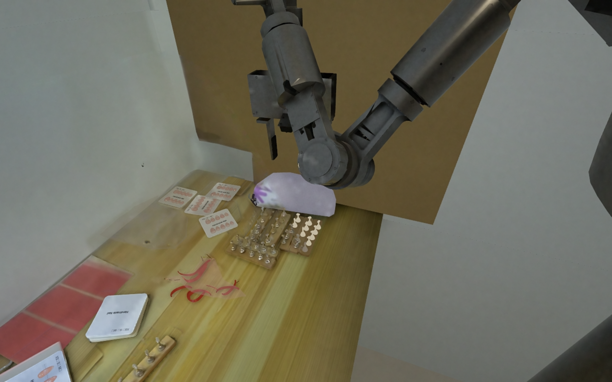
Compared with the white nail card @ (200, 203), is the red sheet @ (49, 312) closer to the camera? Yes
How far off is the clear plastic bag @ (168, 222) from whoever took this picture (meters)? About 0.684 m
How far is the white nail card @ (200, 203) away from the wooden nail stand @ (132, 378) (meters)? About 0.409 m
